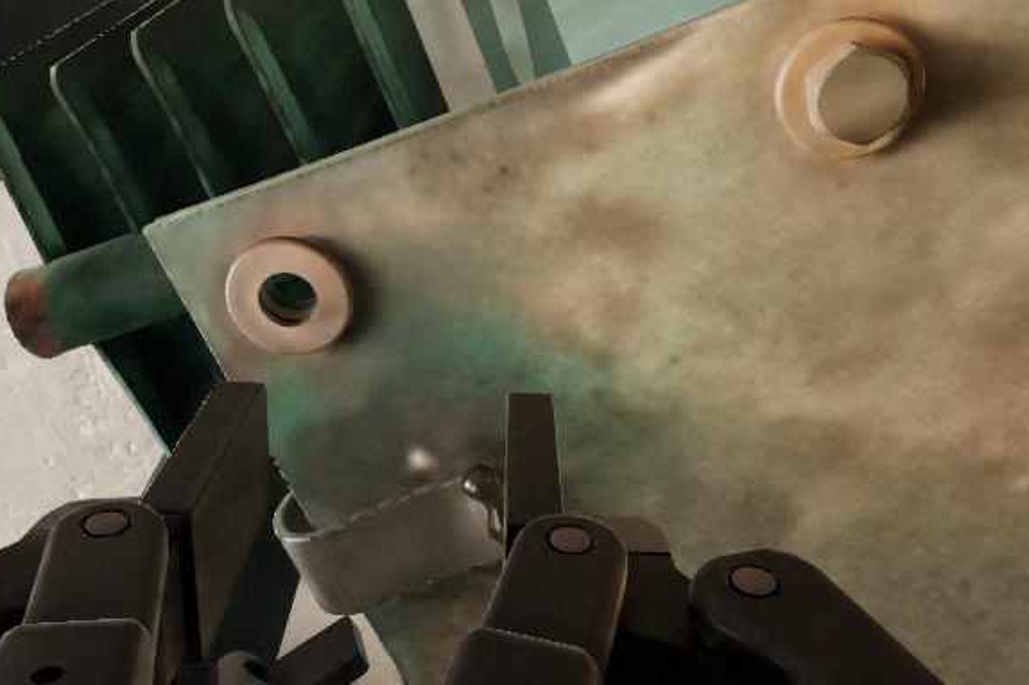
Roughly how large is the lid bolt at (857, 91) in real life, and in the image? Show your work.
True size ≈ 1.5 cm
Edges: (828, 55), (888, 131)
Size in pixels = √((888 - 828)² + (131 - 55)²) = 97 px
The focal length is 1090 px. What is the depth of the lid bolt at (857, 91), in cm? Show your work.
Depth = focal length × true size / size in pixels = 1090 × 1.5 / 97 = 16.9 cm
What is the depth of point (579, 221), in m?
0.193
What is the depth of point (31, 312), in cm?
54.5
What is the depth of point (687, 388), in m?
0.205
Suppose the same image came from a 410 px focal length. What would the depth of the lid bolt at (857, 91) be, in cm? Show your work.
Depth = focal length × true size / size in pixels = 410 × 1.5 / 97 = 6.3 cm
